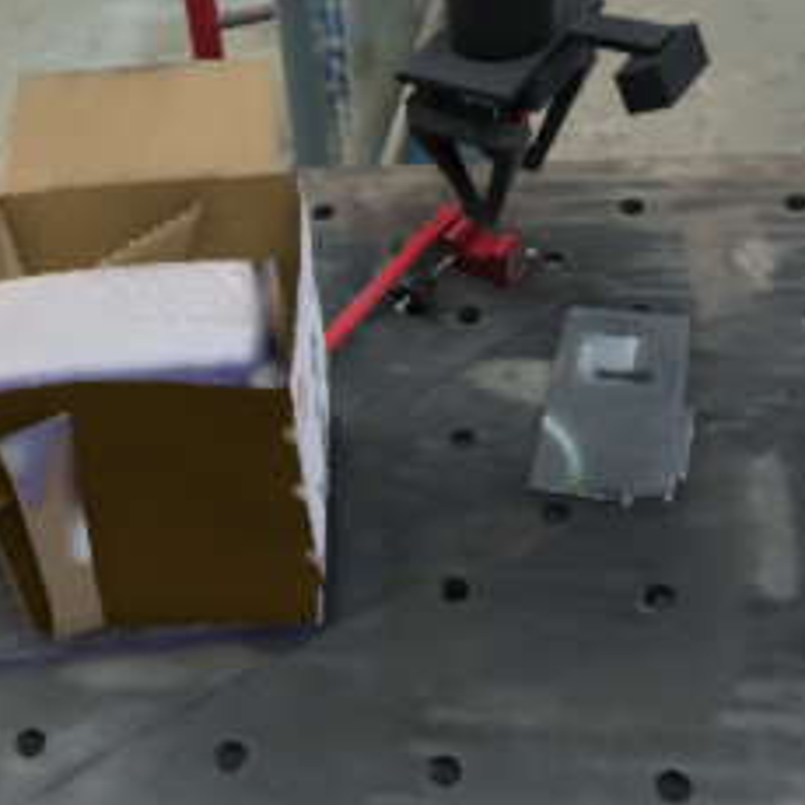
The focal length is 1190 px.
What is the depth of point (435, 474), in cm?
65.1
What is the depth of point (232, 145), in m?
0.56
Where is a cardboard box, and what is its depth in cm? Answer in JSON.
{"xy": [169, 372], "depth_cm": 47.1}
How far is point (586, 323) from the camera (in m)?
0.70
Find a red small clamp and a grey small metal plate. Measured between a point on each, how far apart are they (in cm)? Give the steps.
Red small clamp: pixel (495, 253), depth ≈ 71.5 cm
Grey small metal plate: pixel (614, 425), depth ≈ 65.1 cm
Difference in the image plane ≈ 11.9 cm
Depth difference = 71.5 − 65.1 = 6.4 cm
Straight-line distance = √(difference in the image plane² + depth difference²) = √(11.9² + 6.4²) = 13.5 cm
